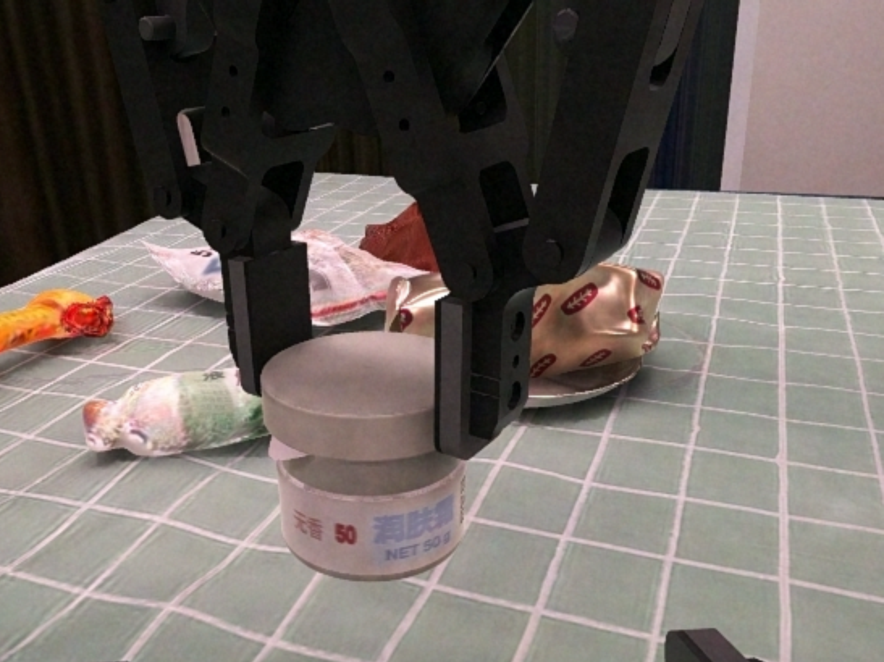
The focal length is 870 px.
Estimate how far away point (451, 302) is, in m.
0.178
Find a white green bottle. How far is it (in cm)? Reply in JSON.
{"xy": [178, 401], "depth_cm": 39.7}
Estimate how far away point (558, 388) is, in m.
0.468
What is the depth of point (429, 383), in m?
0.204
